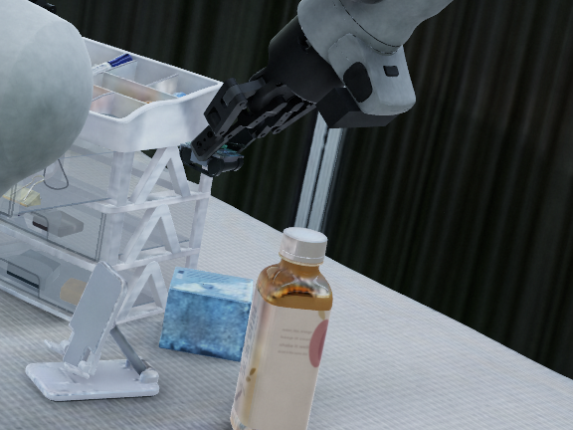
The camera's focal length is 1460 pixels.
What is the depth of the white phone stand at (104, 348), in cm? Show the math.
True size ≈ 9.8 cm
Opposite edges: (68, 324), (159, 386)
Size in the image = sqrt((159 - 68)^2 + (386 - 324)^2) = 110 px
Depth = focal length * true size / size in the image = 1460 * 9.8 / 110 = 130.1 cm
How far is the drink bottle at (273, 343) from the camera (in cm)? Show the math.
True size ≈ 6.8 cm
Opposite edges: (245, 338), (322, 353)
Size in the image = sqrt((322 - 245)^2 + (353 - 338)^2) = 78 px
Depth = focal length * true size / size in the image = 1460 * 6.8 / 78 = 127.3 cm
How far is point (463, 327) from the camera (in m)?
1.64
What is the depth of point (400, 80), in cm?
126.1
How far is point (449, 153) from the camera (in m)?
2.11
